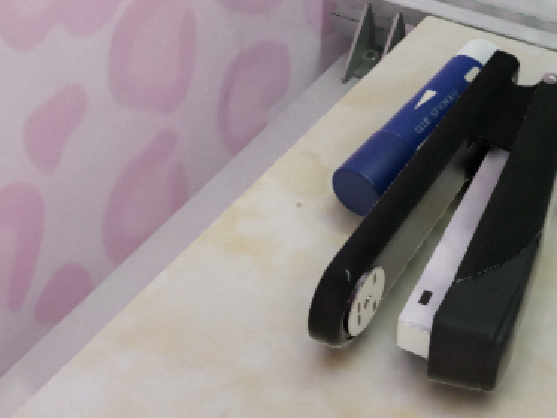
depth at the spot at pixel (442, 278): 17.8 inches
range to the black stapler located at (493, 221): 18.1 inches
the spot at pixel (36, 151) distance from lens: 20.5 inches
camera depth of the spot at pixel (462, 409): 17.2 inches
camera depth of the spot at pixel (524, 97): 20.1 inches
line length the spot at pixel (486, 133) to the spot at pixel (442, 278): 2.9 inches
